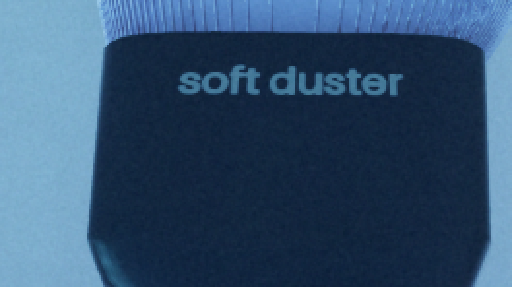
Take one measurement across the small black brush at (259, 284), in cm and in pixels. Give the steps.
Physical size ≈ 3.6 cm
Opposite edges: (102, 284), (476, 286)
Apparent size = sqrt((476 - 102)^2 + (286 - 284)^2) = 374 px
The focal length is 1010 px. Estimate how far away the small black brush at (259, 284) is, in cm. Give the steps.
Distance = focal length * physical size / apparent size = 1010 * 3.6 / 374 = 9.7 cm
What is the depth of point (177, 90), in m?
0.109
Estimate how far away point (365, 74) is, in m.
0.110
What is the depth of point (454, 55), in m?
0.112
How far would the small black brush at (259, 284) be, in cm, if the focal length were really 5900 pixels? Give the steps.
Distance = focal length * physical size / apparent size = 5900 * 3.6 / 374 = 56.8 cm
